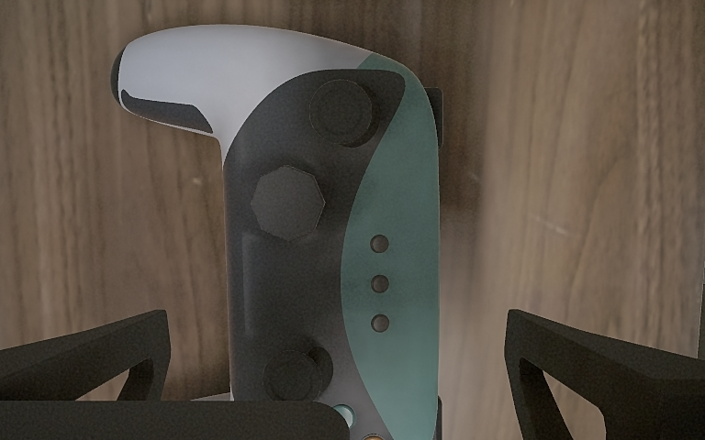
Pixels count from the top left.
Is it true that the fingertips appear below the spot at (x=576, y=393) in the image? no
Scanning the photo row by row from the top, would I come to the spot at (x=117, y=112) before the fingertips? yes
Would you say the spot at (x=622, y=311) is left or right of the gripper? right
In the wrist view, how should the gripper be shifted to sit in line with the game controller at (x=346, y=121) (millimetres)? 2 right / 52 up
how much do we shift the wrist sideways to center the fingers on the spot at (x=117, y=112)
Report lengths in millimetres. 80 left
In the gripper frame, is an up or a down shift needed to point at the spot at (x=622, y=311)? down
